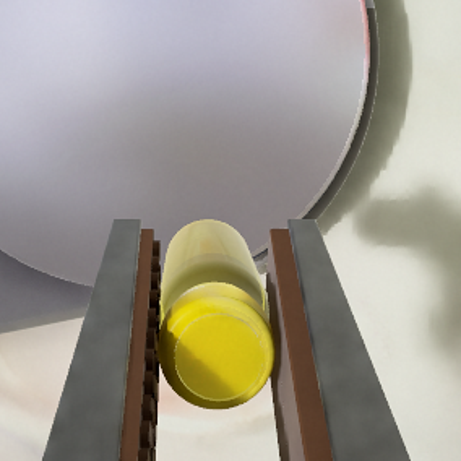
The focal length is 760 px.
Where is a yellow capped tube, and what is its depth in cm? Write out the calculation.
Location: (231, 354)
Endpoints: (175, 357), (262, 357)
Apparent span = 262 - 175 = 87 px
Physical span: about 1.2 cm
Depth = focal length * physical span / apparent span = 760 * 1.2 / 87 = 10.5 cm
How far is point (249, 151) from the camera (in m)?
0.230
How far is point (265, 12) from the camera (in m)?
0.226
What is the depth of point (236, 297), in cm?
10.5
